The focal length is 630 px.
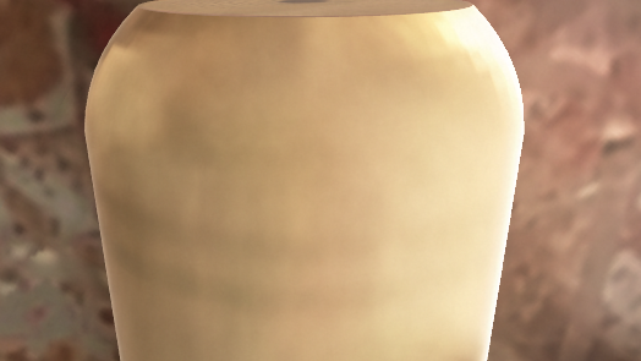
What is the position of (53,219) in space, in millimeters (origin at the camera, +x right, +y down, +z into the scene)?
(-58, 9, 136)

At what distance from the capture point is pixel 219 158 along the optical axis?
0.069 meters

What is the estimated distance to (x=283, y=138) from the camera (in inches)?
2.65

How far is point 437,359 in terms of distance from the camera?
0.273 ft

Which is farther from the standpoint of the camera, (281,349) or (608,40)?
(608,40)

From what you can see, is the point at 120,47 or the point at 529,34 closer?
the point at 120,47

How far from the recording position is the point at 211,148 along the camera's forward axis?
69 millimetres

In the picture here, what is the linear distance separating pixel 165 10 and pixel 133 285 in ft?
0.117

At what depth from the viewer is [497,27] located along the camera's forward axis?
0.413 feet

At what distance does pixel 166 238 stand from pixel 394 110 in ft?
0.100

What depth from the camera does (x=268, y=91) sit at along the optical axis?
0.221ft

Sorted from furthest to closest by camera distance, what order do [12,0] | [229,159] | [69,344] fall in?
1. [69,344]
2. [12,0]
3. [229,159]

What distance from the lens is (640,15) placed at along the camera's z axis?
0.125 metres

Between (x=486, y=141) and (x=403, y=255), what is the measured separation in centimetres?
1.7

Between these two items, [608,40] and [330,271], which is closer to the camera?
[330,271]

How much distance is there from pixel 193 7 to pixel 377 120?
32 millimetres

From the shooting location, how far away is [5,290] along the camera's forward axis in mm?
141

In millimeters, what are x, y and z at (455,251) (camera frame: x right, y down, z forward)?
(17, 9, 78)

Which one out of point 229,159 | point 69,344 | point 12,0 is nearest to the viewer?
point 229,159

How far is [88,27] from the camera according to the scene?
0.409 feet

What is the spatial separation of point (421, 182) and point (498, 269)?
2.7 centimetres

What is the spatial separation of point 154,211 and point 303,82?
2.4 cm

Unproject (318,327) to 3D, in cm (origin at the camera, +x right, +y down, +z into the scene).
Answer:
(0.0, 1.7, 7.5)
